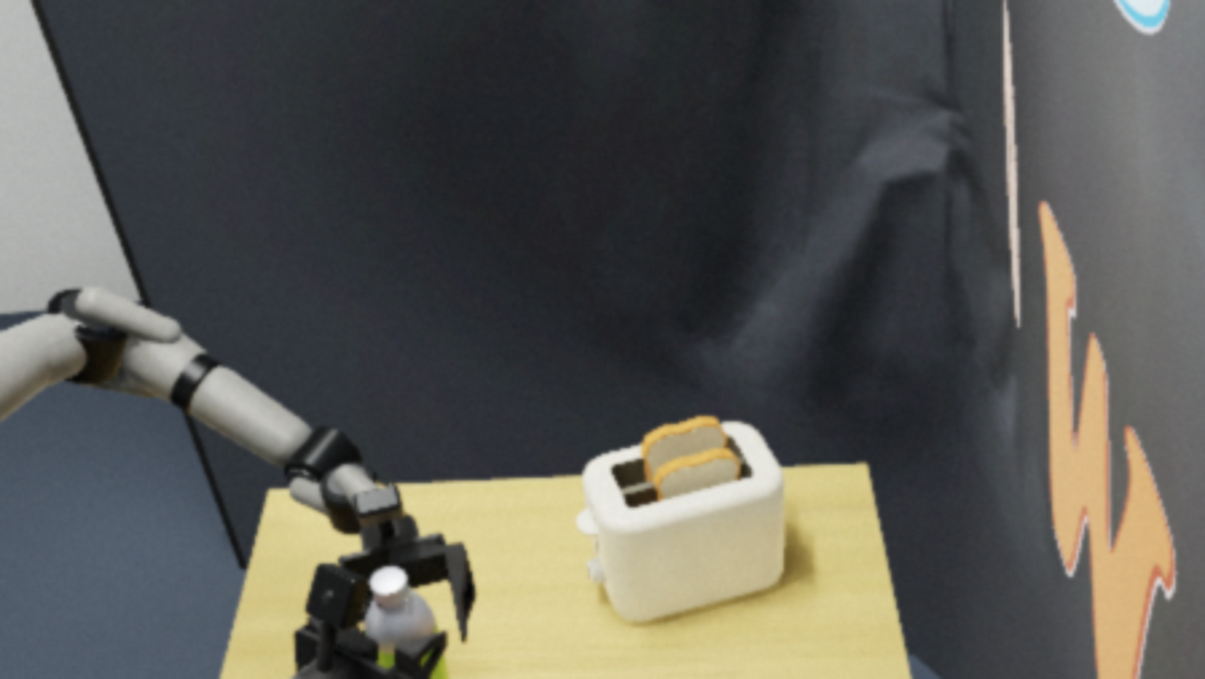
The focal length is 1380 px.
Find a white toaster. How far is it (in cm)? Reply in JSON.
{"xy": [709, 559], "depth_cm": 151.7}
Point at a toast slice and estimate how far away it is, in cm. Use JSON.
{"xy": [683, 476], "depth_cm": 148.6}
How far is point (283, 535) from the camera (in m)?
1.777
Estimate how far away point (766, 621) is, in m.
1.539
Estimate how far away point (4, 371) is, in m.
1.293
